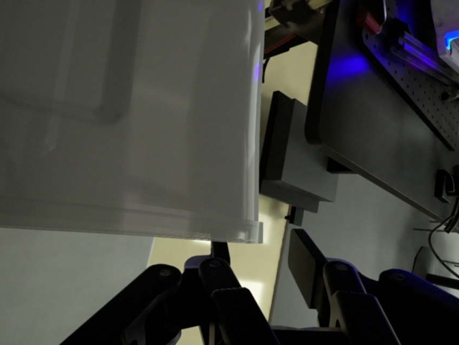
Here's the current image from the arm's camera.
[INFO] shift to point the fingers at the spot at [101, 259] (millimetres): left by 94; down by 25
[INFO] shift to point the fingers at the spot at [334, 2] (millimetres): right by 134; up by 191
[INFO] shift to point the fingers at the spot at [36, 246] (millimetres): left by 123; down by 7
